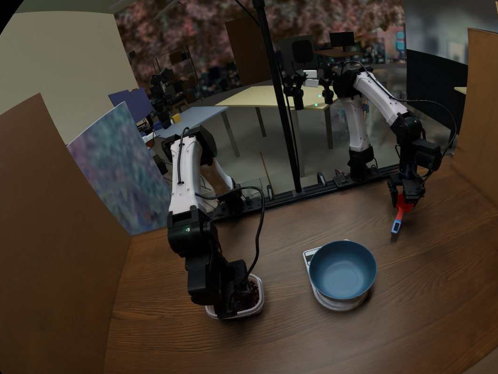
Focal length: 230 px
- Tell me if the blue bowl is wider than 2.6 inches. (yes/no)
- Yes
